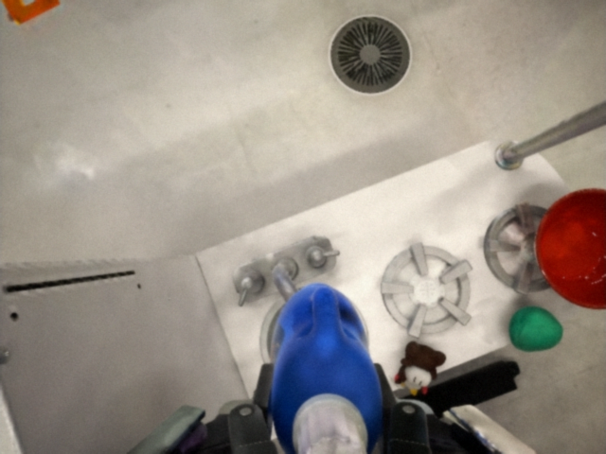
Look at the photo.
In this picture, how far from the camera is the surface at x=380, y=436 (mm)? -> 141 millimetres
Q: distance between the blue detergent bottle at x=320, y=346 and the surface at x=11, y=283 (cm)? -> 18.3 centimetres
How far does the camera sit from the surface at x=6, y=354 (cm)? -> 18.0 centimetres
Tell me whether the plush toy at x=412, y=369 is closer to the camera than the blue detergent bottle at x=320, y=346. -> no
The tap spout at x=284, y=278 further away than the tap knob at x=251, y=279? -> no
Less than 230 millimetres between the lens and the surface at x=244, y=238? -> no
